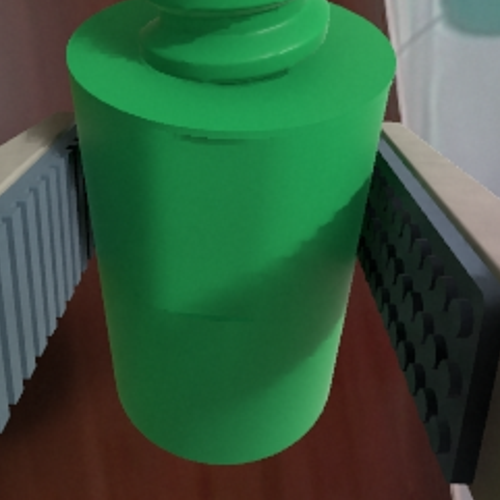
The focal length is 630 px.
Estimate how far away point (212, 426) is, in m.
0.100
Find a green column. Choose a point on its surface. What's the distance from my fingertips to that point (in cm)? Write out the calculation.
Where the fingertips would meet: pixel (226, 179), depth ≈ 10.3 cm
Green column: pixel (231, 225), depth ≈ 7.5 cm
Ahead = object depth - fingertip depth = 7.5 - 10.3 = -2.8 cm
Right of the fingertips ≈ 0.1 cm
Down from the fingertips ≈ 0.6 cm
Distance = √(ahead² + right² + down²) = √((-2.8)² + 0.1² + 0.6²) = 2.9 cm
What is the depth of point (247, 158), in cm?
6.8
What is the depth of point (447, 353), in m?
0.056
